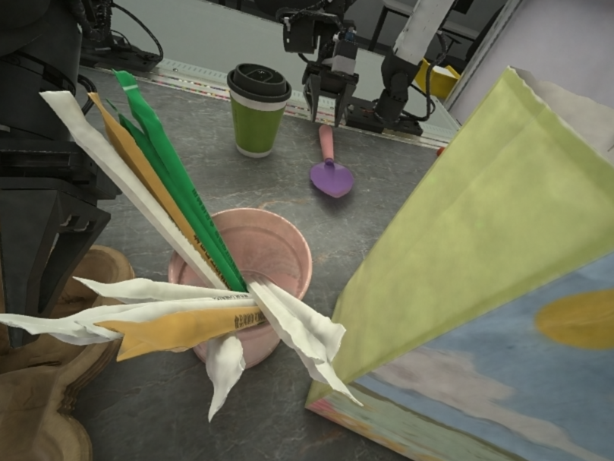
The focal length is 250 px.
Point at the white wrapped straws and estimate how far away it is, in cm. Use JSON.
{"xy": [326, 373], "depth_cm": 7.8}
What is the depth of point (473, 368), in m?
0.094
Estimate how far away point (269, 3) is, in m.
1.725
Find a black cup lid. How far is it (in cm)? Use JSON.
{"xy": [253, 83], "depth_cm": 33.4}
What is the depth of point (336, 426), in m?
0.222
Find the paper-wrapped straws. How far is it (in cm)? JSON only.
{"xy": [137, 192], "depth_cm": 13.9}
